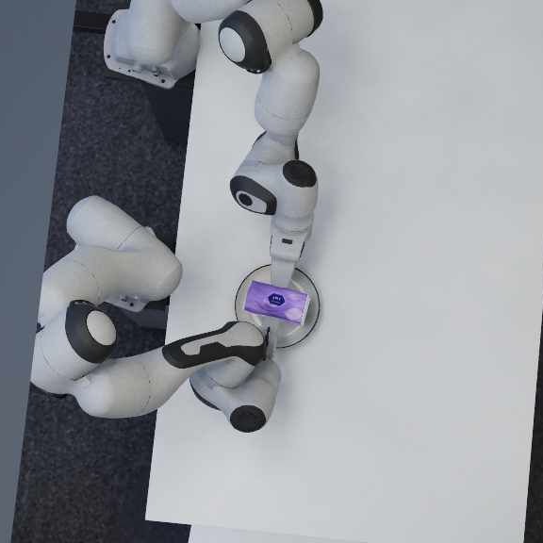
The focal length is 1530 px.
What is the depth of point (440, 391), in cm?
325.7
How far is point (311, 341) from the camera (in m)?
3.268
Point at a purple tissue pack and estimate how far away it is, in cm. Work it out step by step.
Pixel: (267, 300)
Edges: (246, 294), (307, 310)
Apparent span = sqrt((307 - 246)^2 + (310 - 294)^2) = 63 px
Real span ≈ 13.1 cm
Depth = focal length * real span / apparent span = 1530 * 13.1 / 63 = 318.1 cm
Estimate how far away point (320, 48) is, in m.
3.350
